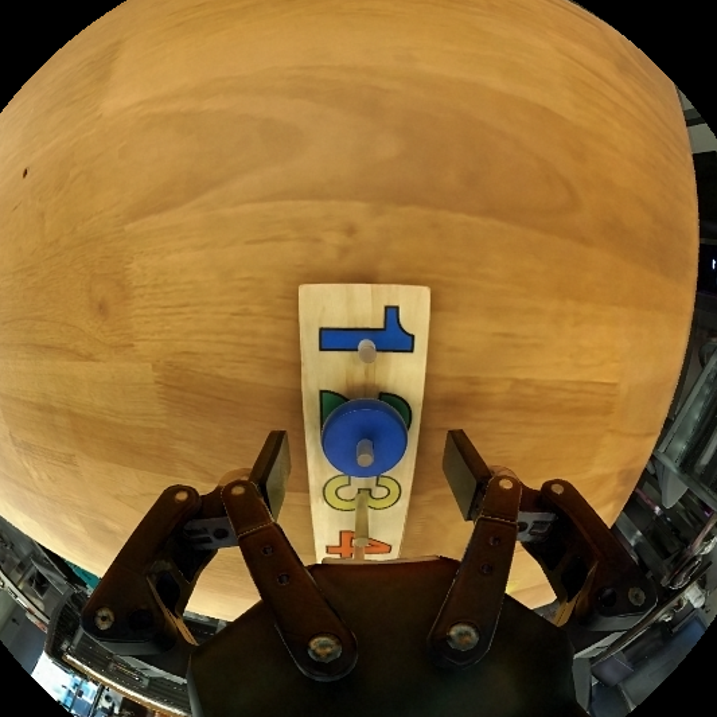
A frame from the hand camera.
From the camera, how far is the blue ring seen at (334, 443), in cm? Depth: 12.5 centimeters.
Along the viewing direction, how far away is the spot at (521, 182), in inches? I'd estimate 4.5 inches.
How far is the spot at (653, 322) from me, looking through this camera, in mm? 136 millimeters or so.
